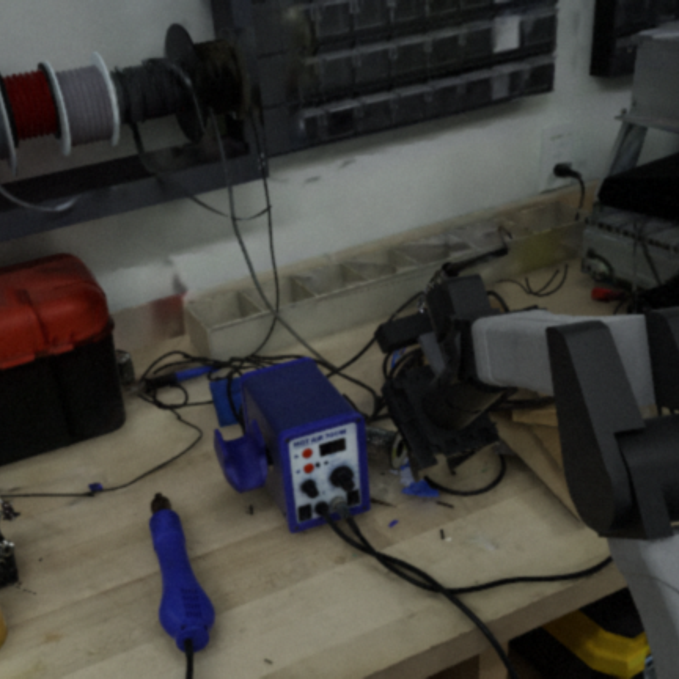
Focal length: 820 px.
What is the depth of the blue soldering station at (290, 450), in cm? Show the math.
Actual size ≈ 20.5 cm
Opposite edges: (285, 361), (296, 532)
Size in pixels = √((296 - 285)² + (532 - 361)²) = 171 px
Depth = focal length × actual size / size in pixels = 820 × 20.5 / 171 = 98.3 cm
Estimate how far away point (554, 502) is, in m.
0.932
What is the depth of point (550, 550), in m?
0.866
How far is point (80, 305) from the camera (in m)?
1.086
